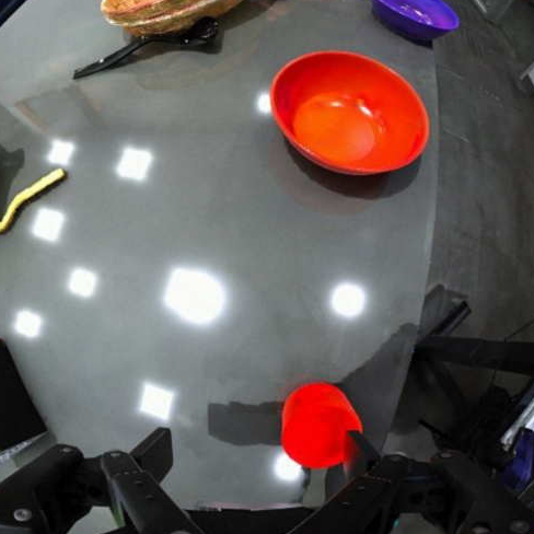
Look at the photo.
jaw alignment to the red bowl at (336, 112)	7.4 cm to the right / 26.6 cm up
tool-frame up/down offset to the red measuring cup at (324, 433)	2.9 cm down
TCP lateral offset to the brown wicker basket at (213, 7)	5.8 cm to the left
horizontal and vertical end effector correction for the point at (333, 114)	7.0 cm to the right / 26.3 cm up
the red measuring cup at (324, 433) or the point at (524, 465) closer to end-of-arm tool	the red measuring cup at (324, 433)
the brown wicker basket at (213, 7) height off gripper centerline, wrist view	41.9 cm up
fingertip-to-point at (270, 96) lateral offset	0.8 cm to the right
